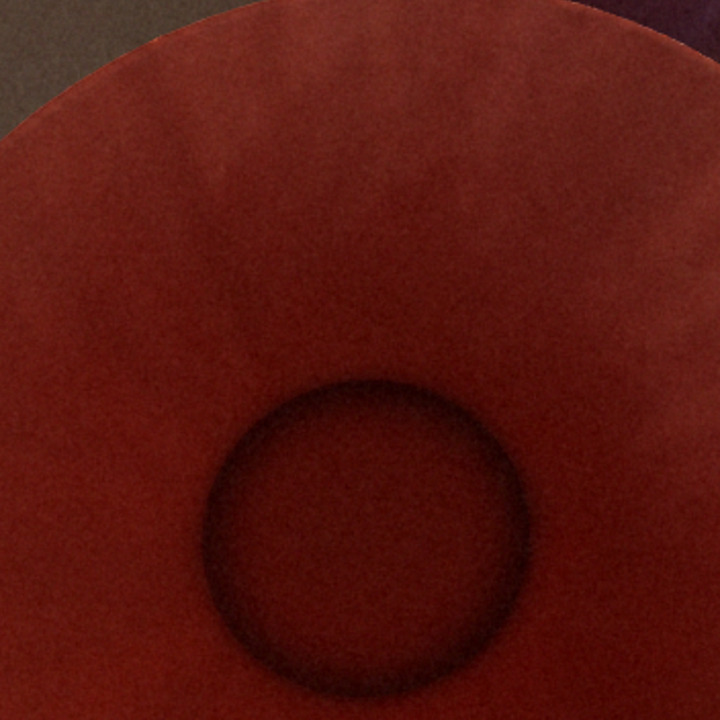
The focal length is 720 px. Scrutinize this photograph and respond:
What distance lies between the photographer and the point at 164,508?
9.4 cm

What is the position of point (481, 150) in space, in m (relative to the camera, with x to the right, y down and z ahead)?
(0.011, -0.018, 0.059)

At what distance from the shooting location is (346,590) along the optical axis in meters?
0.112

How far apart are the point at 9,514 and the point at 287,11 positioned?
0.046 m

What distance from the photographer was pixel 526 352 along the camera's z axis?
9.1cm

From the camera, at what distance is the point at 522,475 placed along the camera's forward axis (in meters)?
0.114

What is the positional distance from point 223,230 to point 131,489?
0.119 feet

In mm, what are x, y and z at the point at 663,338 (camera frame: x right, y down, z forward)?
(30, -1, 69)

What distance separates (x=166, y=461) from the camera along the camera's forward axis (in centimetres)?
9.1

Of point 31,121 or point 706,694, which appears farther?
point 706,694

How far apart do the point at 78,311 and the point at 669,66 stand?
0.050 metres

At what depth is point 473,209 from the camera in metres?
0.068

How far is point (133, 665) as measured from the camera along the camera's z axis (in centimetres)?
7.4

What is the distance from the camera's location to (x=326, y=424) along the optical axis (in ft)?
0.386

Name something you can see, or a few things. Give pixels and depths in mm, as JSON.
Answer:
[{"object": "orange-red plastic cup", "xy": [281, 363], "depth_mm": 100}]

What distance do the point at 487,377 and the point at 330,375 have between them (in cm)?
2.5
